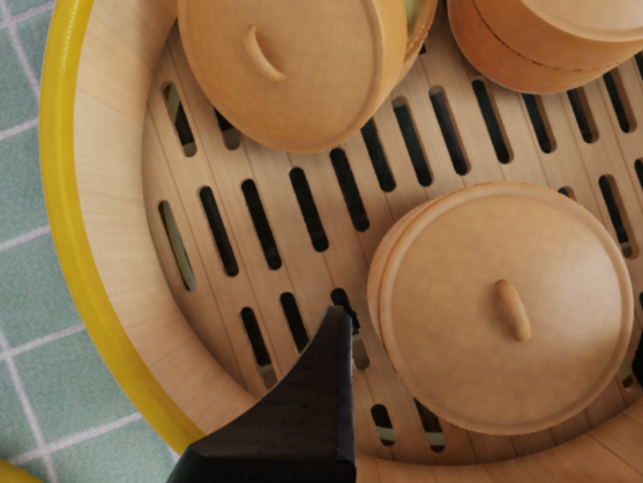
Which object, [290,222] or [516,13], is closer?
[516,13]

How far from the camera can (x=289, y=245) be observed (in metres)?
0.158

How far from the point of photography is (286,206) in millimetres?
158

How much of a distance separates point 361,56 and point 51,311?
14.9 cm

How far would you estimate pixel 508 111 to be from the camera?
0.513ft

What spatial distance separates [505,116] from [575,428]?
4.19 inches

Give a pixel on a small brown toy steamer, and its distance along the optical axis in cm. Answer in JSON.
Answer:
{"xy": [481, 57], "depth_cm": 14.3}

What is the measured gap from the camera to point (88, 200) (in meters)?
0.123

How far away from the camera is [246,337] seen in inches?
6.28

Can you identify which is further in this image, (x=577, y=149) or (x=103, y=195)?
(x=577, y=149)

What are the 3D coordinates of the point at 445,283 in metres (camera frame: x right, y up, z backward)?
(0.029, -0.010, -0.111)

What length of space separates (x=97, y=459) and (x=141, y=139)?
0.398 ft

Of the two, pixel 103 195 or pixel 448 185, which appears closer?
pixel 103 195

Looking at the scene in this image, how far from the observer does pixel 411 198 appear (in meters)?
0.157

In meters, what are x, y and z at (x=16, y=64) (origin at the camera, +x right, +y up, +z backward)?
(-0.116, 0.067, -0.180)

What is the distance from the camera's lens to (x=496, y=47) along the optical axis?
134mm

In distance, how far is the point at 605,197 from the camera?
0.174m

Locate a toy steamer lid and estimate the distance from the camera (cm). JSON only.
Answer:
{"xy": [460, 288], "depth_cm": 11.0}

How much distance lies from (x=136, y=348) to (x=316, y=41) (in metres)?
0.088
